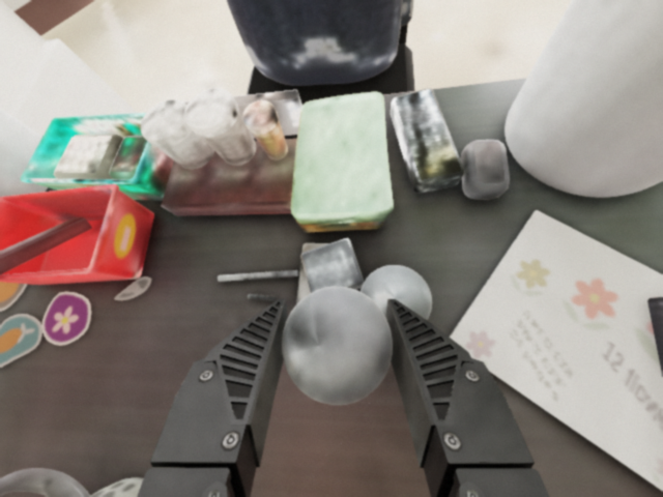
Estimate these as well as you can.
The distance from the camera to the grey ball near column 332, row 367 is 100 millimetres.
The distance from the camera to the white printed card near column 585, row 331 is 194 millimetres.
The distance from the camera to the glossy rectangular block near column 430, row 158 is 242 millimetres.
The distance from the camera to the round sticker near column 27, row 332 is 270 millimetres.
